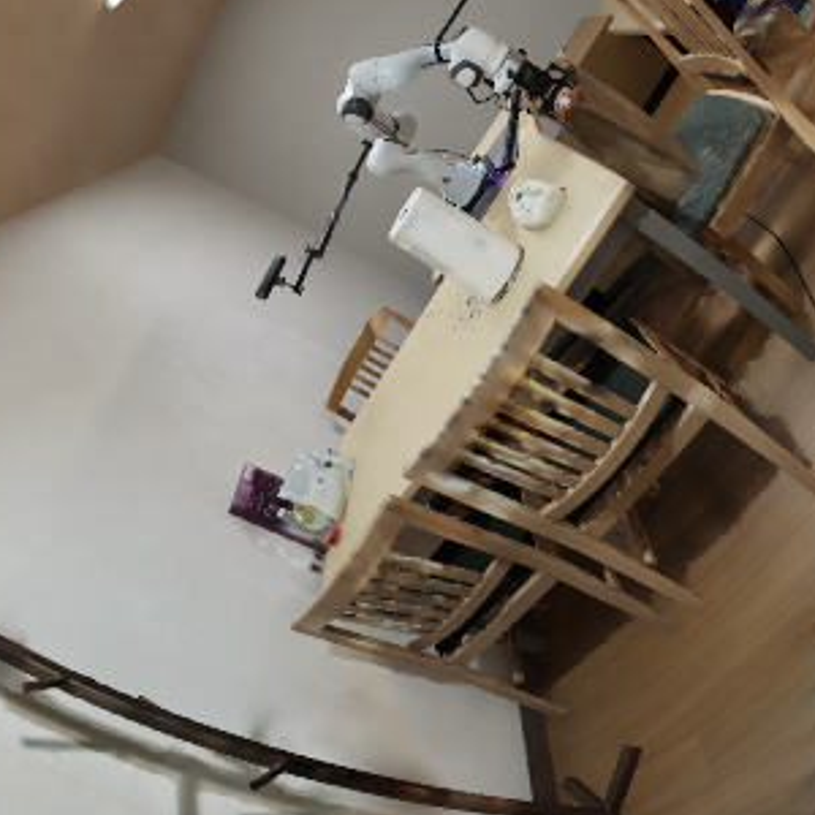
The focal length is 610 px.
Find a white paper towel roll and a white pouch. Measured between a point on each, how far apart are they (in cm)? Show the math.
White paper towel roll: at (433, 229), depth ~ 133.4 cm
White pouch: at (332, 490), depth ~ 178.9 cm
Gap across the image ~ 72.2 cm
Depth gap = 178.9 - 133.4 = 45.5 cm
Straight-line distance = sqrt(gap across the image**2 + depth gap**2) = sqrt(72.2**2 + 45.5**2) = 85.3 cm
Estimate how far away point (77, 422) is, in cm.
167.7
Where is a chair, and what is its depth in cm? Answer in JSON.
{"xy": [615, 381], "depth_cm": 131.0}
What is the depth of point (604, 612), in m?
1.585
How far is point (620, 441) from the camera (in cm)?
108.1
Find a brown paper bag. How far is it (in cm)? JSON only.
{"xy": [661, 158], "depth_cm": 132.5}
